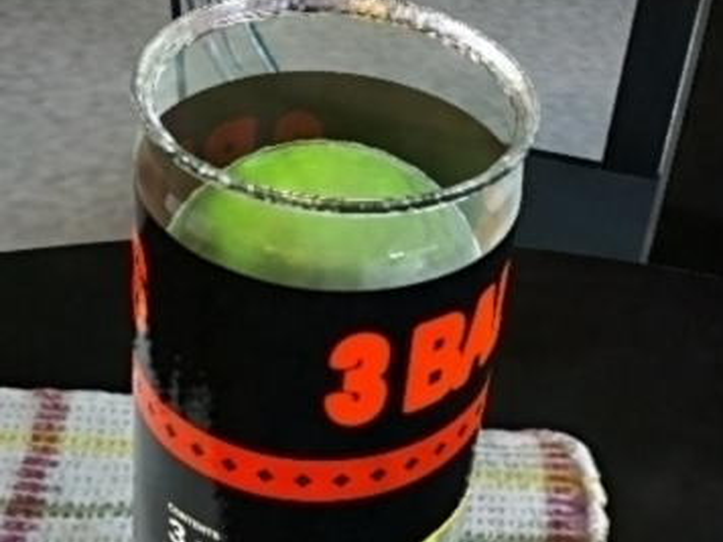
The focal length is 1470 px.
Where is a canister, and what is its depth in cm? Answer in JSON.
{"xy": [291, 530], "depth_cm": 28.3}
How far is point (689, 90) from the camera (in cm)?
72.3
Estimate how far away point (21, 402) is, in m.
0.493
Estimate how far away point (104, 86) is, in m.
2.064
